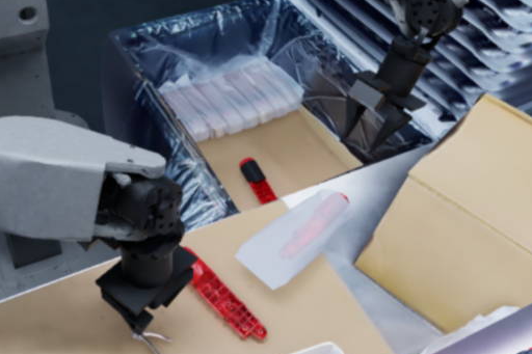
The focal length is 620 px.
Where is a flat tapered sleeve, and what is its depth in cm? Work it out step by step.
Position in the image: (296, 241)
Edges: (280, 215), (315, 257)
Size in pixels = √((315 − 280)² + (257 − 215)²) = 55 px
True size ≈ 7.9 cm
Distance from the camera = focal length × true size / size in pixels = 620 × 7.9 / 55 = 89.1 cm
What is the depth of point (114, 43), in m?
1.28
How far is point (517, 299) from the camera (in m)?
0.81
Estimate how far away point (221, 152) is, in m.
1.41
